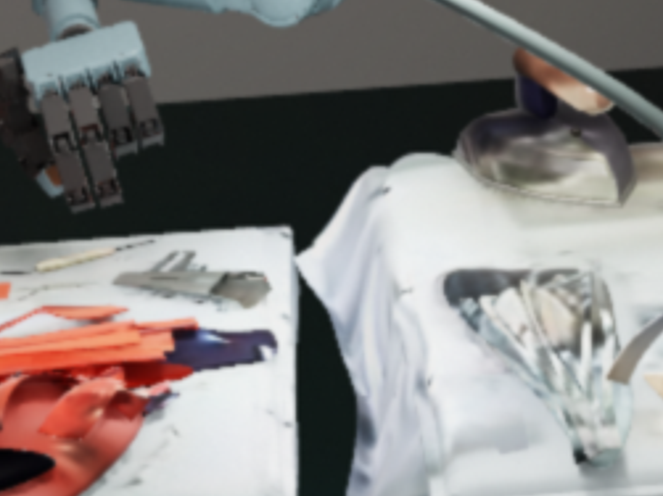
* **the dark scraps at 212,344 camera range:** 10.4 feet
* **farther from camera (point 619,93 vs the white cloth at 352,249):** the white cloth at 352,249
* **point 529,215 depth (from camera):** 10.9 feet
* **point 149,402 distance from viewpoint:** 10.1 feet
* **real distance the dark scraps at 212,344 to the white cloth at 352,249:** 0.9 feet
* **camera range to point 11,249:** 11.2 feet
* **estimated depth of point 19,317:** 10.5 feet
